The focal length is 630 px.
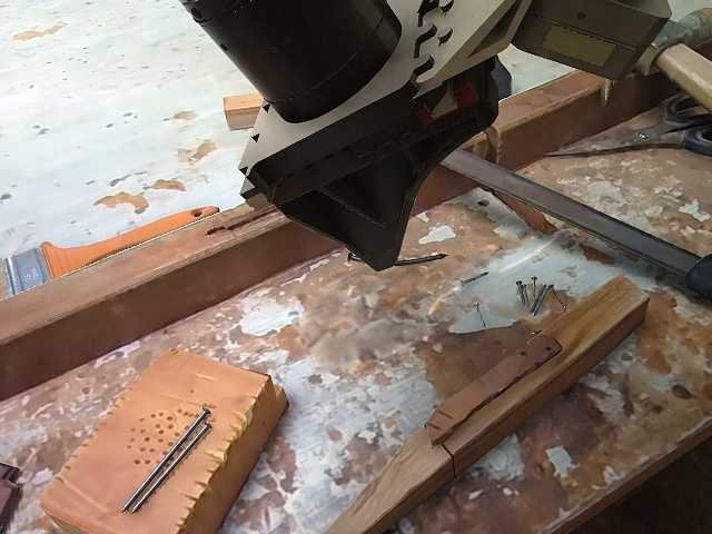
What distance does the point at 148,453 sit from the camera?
304mm

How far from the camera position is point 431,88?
20.0 cm

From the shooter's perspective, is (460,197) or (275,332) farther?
(460,197)

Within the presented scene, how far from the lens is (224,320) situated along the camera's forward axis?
1.363 ft

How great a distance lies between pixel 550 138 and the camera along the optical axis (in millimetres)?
502

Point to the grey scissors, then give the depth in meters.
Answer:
(691, 130), 0.500 meters

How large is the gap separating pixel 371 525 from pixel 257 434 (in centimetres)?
8.1

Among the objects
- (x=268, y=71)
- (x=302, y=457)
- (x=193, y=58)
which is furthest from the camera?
(x=193, y=58)

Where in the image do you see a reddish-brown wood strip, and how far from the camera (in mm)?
[461,405], 316 mm

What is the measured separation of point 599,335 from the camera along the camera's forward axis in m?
0.347

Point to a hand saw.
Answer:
(547, 204)

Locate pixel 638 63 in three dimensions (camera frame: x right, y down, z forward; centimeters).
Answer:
(22.4, -16.1, 50.0)

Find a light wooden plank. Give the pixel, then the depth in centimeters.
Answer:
(388, 504), 29.1 centimeters

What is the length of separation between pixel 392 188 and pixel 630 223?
253mm

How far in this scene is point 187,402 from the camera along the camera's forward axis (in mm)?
322

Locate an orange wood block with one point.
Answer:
(215,492)

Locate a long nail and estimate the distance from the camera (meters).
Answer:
(160, 480), 0.291 meters

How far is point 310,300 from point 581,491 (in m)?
0.200

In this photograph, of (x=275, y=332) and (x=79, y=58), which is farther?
(x=79, y=58)

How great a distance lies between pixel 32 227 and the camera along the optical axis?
0.507 metres

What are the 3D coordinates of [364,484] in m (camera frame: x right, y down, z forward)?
(0.004, 0.112, 0.325)

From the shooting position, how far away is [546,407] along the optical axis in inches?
13.68

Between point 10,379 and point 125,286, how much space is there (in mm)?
88
